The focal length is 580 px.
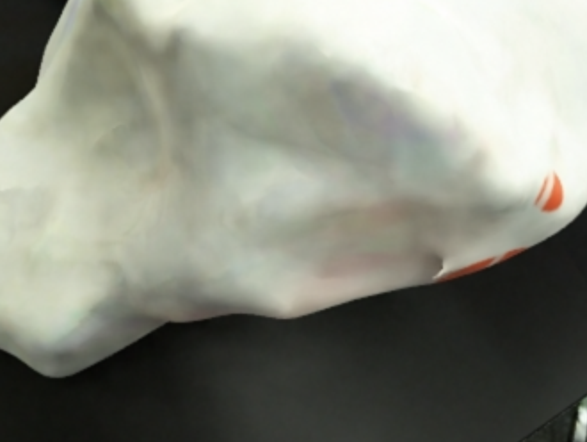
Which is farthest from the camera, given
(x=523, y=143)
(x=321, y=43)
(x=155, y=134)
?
(x=155, y=134)

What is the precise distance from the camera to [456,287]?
0.36 metres

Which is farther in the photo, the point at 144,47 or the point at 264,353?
the point at 264,353

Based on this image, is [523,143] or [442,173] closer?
[442,173]

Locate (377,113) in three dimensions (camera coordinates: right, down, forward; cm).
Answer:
(2.1, -2.6, 14.0)

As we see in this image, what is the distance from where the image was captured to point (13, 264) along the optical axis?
21.6 centimetres

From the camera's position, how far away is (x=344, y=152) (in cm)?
15.2

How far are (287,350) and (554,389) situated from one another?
162mm

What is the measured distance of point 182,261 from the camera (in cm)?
17.4

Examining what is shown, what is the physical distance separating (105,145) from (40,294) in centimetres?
6.1

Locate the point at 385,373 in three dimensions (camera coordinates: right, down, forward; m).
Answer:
(0.049, 0.080, 0.307)

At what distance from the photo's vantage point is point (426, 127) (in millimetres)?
143

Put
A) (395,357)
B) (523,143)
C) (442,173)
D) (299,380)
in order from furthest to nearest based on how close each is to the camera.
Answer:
1. (395,357)
2. (299,380)
3. (523,143)
4. (442,173)

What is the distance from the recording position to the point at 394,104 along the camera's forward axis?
0.14 m

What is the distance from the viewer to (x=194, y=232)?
0.563 feet

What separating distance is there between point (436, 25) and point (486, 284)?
257 millimetres

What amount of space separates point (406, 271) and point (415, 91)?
0.266 feet

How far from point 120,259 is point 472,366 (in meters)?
0.22

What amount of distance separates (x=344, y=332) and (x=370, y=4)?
0.21 meters

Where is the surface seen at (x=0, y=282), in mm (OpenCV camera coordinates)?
(-107, 22, 217)

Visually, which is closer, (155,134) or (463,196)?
(463,196)

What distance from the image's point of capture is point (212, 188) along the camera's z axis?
0.544 ft

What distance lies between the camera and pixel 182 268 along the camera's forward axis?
17.4cm
